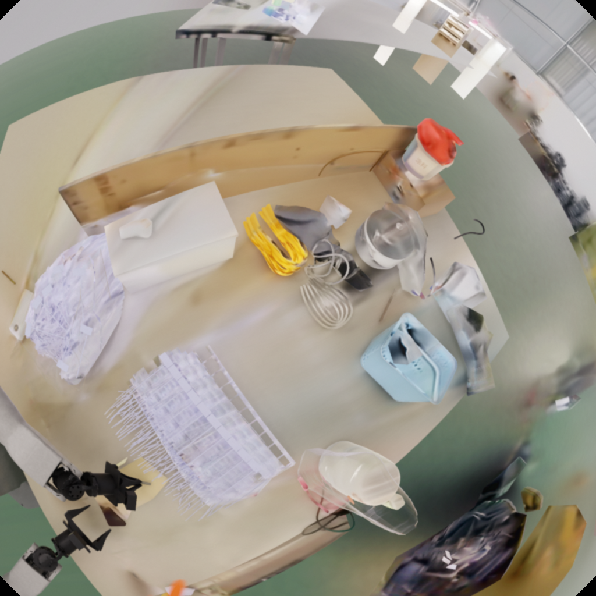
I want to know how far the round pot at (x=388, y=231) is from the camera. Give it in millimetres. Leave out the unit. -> 883
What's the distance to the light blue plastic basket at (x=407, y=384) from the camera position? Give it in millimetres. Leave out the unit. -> 827
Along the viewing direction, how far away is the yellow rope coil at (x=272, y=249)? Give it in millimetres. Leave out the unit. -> 857
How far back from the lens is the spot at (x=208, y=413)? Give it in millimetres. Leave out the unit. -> 626
